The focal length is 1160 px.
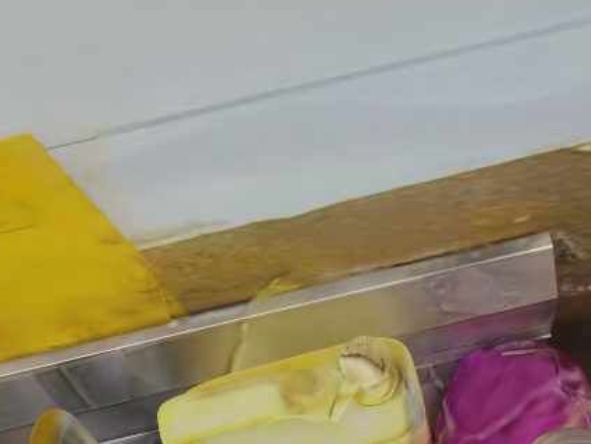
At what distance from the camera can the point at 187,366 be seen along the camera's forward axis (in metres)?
0.806

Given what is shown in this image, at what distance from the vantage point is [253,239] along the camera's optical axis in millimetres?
688

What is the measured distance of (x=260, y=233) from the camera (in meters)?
0.682

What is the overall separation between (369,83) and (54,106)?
0.143 metres

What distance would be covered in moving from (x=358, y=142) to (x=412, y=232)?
147 mm

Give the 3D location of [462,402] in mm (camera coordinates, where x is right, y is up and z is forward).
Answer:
(124, -133, 853)

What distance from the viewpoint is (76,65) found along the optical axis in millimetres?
479

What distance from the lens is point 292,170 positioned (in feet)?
2.005

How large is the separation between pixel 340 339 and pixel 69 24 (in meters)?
0.405

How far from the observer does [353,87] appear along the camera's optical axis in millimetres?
541

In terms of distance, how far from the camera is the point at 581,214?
760mm

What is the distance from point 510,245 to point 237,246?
0.651ft

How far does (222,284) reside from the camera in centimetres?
74.8

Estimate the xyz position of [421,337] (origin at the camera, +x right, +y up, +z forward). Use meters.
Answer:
(0.090, -0.083, 0.827)
